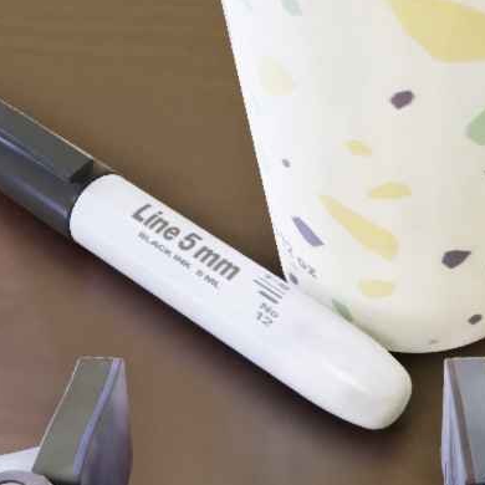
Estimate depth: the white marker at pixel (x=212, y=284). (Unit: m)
The camera is 0.24 m from the white marker at pixel (x=212, y=284).
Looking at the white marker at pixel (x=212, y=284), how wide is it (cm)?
About 2 cm across.
